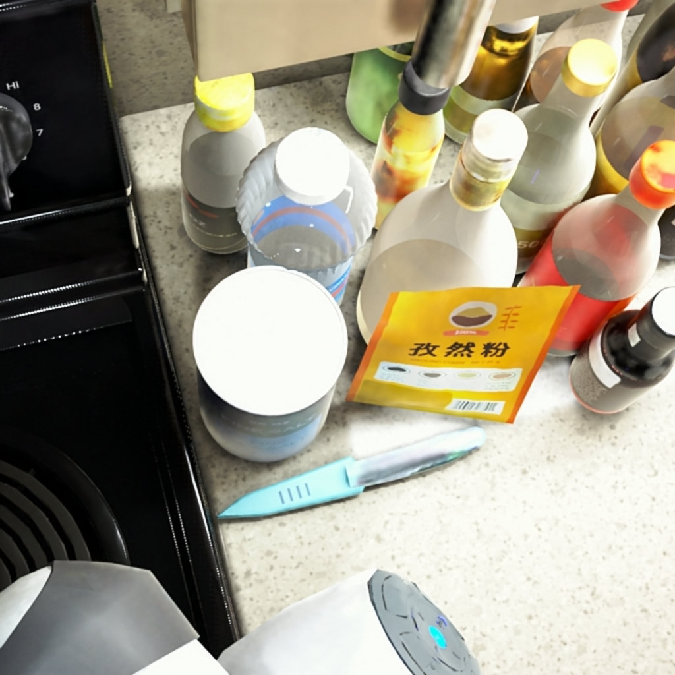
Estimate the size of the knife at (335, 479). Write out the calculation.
True size ≈ 17.3 cm
Edge pixels: (230, 505), (481, 444)
Apparent size = sqrt((481 - 230)^2 + (505 - 444)^2) = 258 px
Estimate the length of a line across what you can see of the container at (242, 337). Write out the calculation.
True size ≈ 8.7 cm
Edge pixels: (192, 339), (335, 386)
Apparent size = sqrt((335 - 192)^2 + (386 - 339)^2) = 151 px
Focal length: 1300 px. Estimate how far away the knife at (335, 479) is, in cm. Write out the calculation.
Distance = focal length * true size / apparent size = 1300 * 17.3 / 258 = 87.2 cm
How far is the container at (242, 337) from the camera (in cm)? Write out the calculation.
Distance = focal length * true size / apparent size = 1300 * 8.7 / 151 = 74.9 cm
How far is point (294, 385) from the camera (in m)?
0.745
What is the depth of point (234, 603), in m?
0.843
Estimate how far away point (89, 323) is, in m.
0.830
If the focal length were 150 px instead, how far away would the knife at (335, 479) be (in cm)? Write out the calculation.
Distance = focal length * true size / apparent size = 150 * 17.3 / 258 = 10.1 cm
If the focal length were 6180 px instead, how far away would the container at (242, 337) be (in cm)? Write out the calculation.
Distance = focal length * true size / apparent size = 6180 * 8.7 / 151 = 356.1 cm
